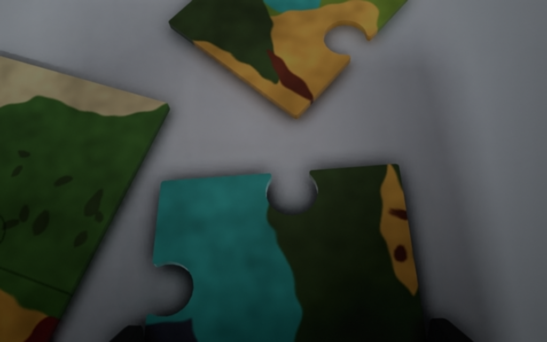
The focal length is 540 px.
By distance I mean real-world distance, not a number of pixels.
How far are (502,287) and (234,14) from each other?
0.105 m

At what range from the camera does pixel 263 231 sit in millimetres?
126

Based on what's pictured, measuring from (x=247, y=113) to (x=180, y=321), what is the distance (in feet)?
0.197

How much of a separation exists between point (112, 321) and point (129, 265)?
0.045 feet

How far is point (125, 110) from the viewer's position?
0.495 feet

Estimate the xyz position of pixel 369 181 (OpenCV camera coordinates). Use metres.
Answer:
(0.023, 0.002, 0.130)

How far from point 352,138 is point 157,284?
62mm

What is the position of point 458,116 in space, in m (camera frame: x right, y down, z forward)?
(0.049, -0.015, 0.145)

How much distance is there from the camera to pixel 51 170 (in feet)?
0.474

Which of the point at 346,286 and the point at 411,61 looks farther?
the point at 411,61

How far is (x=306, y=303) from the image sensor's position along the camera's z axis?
0.118 m

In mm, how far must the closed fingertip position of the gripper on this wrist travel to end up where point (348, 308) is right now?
16

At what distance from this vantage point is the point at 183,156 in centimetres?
14.6

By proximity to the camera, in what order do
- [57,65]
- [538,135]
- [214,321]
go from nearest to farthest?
[214,321] → [538,135] → [57,65]

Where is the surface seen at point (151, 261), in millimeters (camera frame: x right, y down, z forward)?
(-30, 22, 134)

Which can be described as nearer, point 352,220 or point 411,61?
point 352,220

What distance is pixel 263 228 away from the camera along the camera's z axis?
126 millimetres

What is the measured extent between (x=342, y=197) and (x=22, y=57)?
10.8cm

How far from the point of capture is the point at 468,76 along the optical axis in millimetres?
150

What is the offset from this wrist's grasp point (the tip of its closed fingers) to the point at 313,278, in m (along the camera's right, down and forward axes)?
(0.007, -0.012, 0.008)

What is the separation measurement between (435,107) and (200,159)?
65 mm

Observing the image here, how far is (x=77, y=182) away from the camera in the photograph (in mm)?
142

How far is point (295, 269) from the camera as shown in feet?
0.399

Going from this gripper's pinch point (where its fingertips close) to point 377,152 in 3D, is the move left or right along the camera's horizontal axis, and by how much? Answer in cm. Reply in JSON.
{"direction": "right", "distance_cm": 2.5}

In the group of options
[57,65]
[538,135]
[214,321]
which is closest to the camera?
[214,321]
